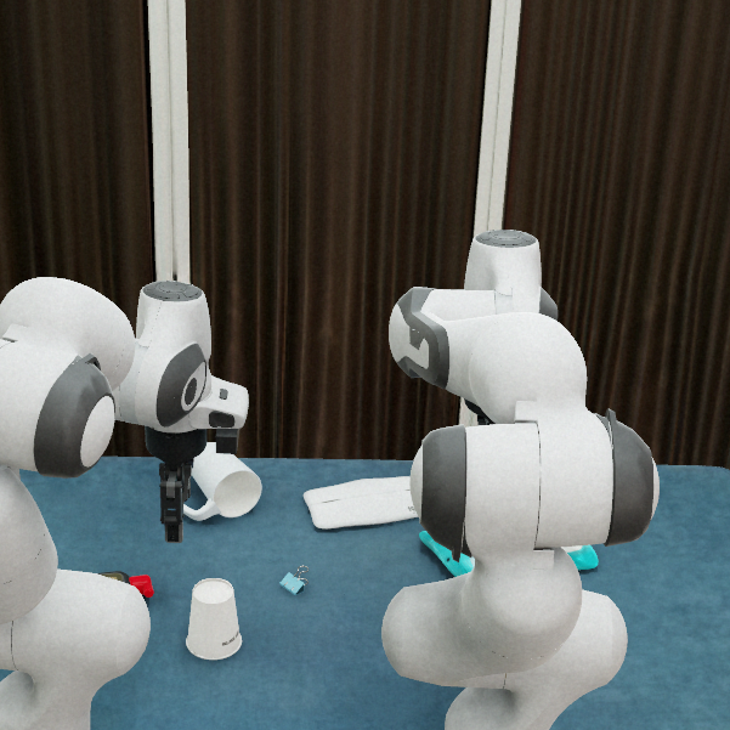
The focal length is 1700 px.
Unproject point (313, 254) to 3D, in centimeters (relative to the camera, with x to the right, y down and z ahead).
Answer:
(-8.8, -19.0, 293.4)

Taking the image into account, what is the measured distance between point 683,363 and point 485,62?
60.5 centimetres

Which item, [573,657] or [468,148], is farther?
[468,148]

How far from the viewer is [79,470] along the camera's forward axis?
5.021 ft

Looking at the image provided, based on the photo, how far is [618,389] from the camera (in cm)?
297.6

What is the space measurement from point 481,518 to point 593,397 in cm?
157.5

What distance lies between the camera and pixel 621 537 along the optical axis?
4.881 feet

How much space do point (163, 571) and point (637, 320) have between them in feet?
3.178

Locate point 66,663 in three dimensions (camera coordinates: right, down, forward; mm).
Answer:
(-306, 306, 1738)

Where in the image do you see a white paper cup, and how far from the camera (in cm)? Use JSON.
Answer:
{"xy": [209, 617], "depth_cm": 221.3}

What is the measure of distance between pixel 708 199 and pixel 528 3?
42.9 cm

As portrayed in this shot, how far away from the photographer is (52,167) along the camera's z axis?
9.275 feet

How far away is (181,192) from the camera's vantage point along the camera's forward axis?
2.803 m

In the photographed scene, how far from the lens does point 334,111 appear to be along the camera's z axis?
2805mm

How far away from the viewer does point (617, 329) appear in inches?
115.13

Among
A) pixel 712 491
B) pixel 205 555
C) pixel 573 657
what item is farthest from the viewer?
pixel 712 491

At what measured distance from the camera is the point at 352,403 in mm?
3118

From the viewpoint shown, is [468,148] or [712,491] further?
[468,148]
